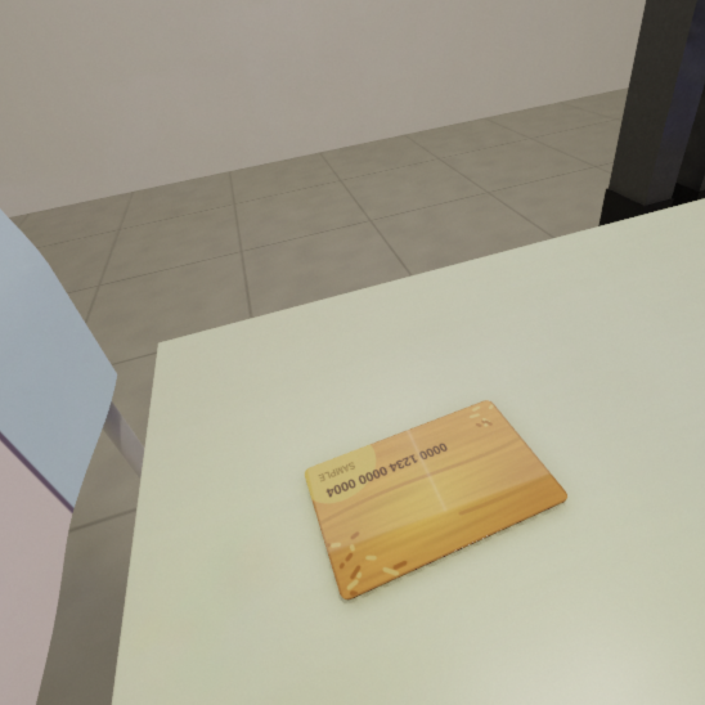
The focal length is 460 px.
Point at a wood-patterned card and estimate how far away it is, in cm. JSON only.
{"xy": [471, 466], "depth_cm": 17.9}
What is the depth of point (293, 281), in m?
1.770
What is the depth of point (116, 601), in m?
0.891
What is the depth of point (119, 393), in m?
1.372
